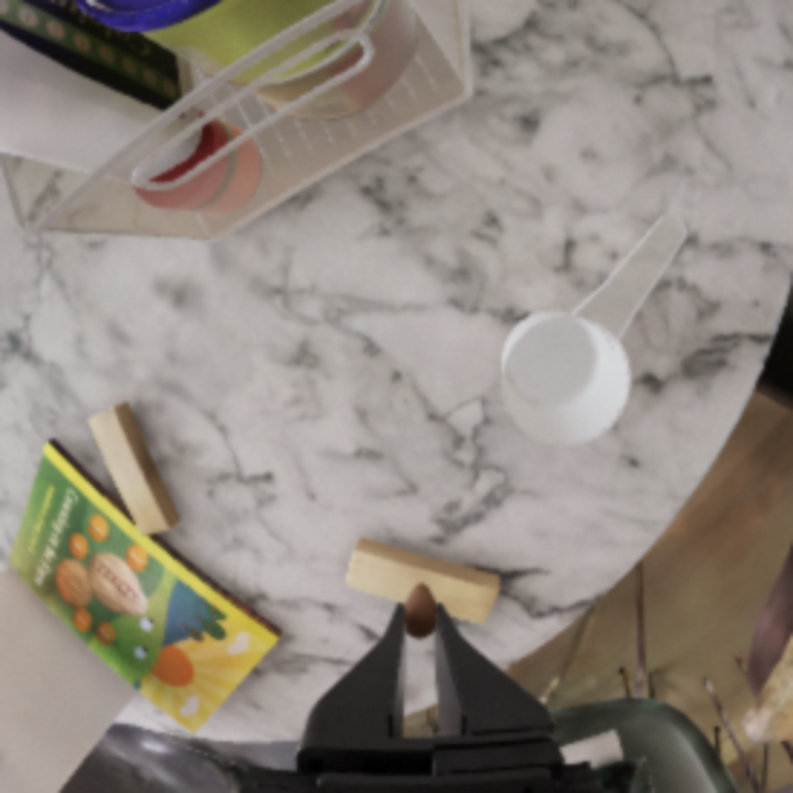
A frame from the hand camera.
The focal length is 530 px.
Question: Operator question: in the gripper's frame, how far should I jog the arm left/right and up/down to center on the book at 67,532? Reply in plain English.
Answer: The gripper should go 23.1 cm left and 1.9 cm down.

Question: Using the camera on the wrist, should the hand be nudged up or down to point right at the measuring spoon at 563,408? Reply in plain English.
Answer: Up.

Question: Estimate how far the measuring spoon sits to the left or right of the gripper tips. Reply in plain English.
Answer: Approximately 6.6 cm right.

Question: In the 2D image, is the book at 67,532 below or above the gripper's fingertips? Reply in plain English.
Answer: The book at 67,532 appears above the gripper's fingertips in the 2D image.

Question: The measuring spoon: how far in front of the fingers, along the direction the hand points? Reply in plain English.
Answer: That'd be 4.9 cm.

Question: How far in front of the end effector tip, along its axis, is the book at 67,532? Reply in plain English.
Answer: Looks like 11.0 cm.

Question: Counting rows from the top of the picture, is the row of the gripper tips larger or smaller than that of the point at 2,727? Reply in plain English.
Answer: The row number is smaller for the gripper tips.

